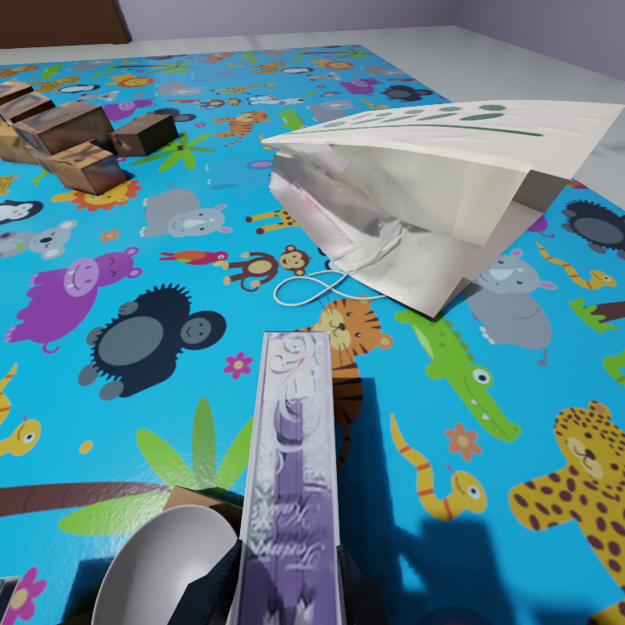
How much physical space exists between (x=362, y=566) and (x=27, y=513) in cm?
27.9

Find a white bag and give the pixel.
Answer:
(473, 168)

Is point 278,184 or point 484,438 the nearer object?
point 484,438

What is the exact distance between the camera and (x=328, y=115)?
0.763 meters

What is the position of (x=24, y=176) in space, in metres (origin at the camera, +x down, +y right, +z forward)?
(-0.276, -0.583, 0.565)

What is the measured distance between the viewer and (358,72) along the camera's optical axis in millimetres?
1004

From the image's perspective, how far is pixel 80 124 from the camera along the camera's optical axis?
53.9 centimetres

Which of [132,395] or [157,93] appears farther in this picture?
[157,93]

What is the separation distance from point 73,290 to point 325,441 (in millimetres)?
415

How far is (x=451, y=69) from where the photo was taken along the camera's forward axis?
1.049 m

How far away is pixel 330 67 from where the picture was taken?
1048 mm

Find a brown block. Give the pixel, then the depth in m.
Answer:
(147,135), 0.602 m

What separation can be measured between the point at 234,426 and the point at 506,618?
25.2 centimetres

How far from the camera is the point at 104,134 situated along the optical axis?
585 mm

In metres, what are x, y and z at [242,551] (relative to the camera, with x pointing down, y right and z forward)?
(0.113, -0.033, 0.132)

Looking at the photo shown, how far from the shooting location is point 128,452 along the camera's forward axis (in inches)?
10.30

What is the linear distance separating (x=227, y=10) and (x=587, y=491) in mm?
2034

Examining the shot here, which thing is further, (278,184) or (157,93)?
(157,93)

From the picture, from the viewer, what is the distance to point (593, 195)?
1.722 feet
